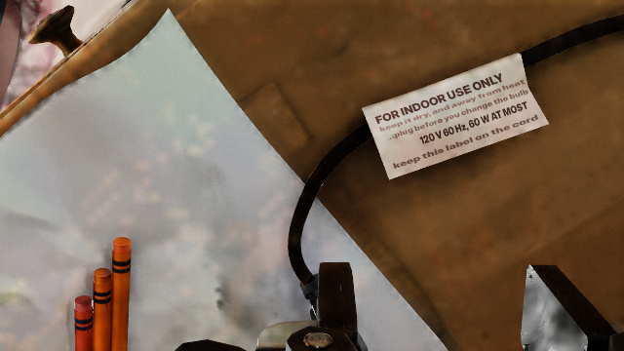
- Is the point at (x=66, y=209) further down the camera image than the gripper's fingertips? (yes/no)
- No.
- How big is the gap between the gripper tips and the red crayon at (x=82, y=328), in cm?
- The fingertips are 20 cm from the red crayon at (x=82, y=328).
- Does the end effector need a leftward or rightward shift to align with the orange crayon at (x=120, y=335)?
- That's left.
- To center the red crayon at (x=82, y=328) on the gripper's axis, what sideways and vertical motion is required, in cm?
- To line the gripper up with the red crayon at (x=82, y=328) in its own frame, it should move 13 cm to the left and 7 cm down.
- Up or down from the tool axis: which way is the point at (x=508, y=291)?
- To aim directly at the point at (x=508, y=291), the end effector must shift, in its own frame, down.
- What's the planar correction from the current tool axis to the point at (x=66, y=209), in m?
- In gripper coordinates, pointing the fingers straight at the point at (x=66, y=209) calls for a shift of 0.13 m to the left and 0.02 m down.
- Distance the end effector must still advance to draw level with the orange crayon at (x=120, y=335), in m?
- Roughly 0.13 m.
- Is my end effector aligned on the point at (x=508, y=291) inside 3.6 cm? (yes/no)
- No
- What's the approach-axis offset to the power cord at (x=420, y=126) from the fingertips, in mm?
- 99 mm or so.
